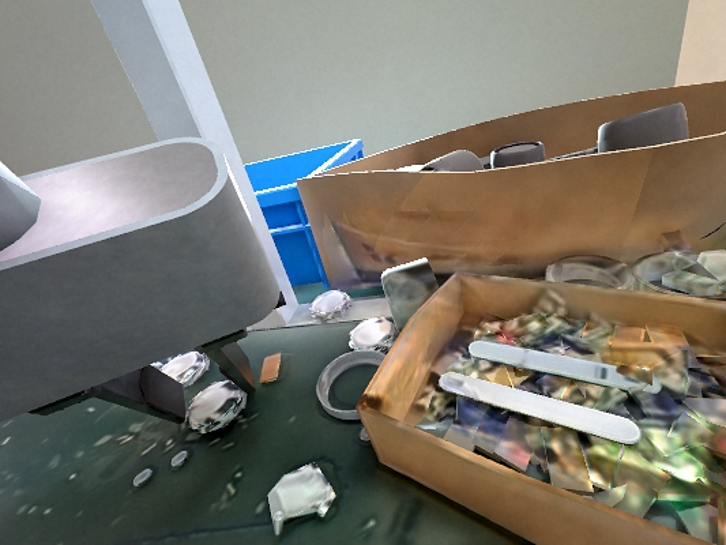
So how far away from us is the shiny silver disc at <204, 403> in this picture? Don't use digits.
two hundred fifty millimetres
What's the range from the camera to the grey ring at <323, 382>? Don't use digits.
two hundred fifty millimetres
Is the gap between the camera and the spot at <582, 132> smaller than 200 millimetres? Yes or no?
no
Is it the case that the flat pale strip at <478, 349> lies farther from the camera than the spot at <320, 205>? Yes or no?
no
